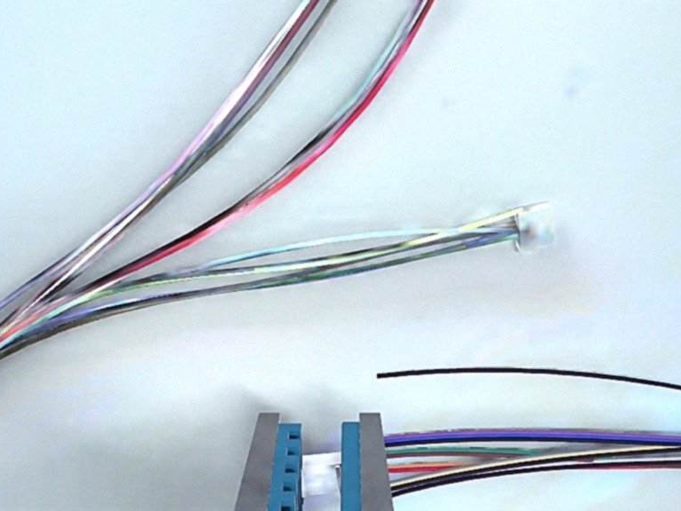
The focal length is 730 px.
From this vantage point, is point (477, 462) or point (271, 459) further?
point (477, 462)

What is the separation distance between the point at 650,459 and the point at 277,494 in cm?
8.5

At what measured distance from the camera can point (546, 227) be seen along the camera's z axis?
128 millimetres

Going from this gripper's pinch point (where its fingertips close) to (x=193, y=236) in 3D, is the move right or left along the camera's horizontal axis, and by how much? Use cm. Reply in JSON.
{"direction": "left", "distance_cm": 2.1}

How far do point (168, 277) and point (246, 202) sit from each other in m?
0.020

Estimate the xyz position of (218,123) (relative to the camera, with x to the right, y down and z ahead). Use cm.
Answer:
(-2.0, -2.1, 11.7)

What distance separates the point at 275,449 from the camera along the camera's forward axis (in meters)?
0.117

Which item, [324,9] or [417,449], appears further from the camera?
[417,449]

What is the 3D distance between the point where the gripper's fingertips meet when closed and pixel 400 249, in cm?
3.9

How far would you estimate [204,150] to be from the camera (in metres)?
0.118

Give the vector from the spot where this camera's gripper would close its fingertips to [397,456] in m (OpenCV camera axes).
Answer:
(0.015, 0.006, 0.020)

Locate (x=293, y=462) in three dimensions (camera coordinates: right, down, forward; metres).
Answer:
(-0.007, 0.032, 0.114)

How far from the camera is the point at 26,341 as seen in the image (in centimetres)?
13.0

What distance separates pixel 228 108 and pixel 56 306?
4.5 centimetres

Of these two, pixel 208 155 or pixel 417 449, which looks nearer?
pixel 208 155

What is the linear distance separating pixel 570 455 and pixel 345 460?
2.26 inches

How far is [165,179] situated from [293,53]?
2.9cm

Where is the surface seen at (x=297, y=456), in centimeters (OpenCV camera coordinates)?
(-0.7, 3.2, 11.6)

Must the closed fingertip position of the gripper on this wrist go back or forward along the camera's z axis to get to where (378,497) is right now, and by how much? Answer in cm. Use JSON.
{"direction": "back", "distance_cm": 2.1}

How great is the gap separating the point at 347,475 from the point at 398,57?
65mm

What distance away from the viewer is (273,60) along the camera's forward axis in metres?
0.113

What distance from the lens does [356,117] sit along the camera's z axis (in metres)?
0.118

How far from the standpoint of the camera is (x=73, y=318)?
129 mm

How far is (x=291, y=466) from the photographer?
11.4 cm

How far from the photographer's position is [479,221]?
0.128m
